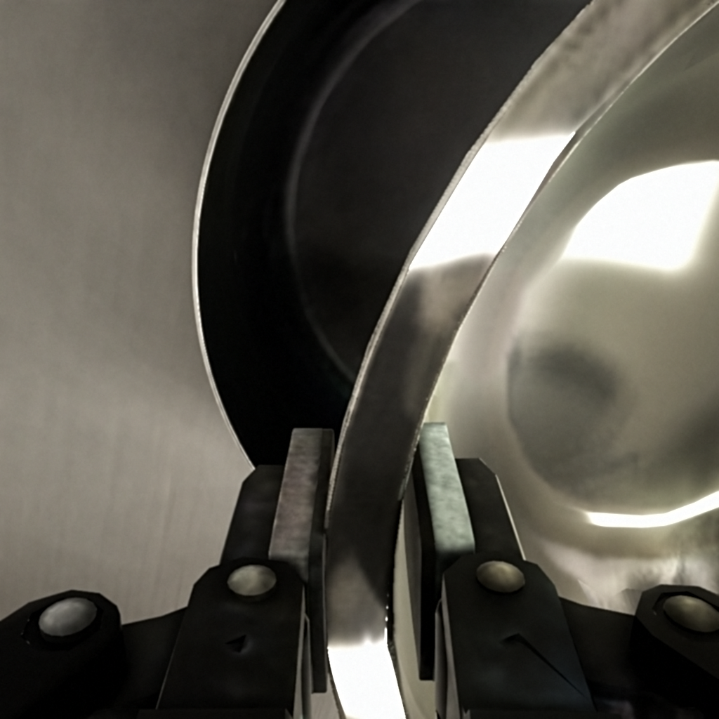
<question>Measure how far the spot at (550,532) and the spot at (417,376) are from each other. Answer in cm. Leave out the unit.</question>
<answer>12.0</answer>
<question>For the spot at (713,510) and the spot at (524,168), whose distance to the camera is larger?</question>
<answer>spot at (713,510)</answer>
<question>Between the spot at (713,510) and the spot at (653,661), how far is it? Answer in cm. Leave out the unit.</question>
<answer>14.5</answer>
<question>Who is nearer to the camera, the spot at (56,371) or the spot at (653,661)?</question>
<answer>spot at (653,661)</answer>
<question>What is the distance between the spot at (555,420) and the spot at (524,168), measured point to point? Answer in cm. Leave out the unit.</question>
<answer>11.2</answer>
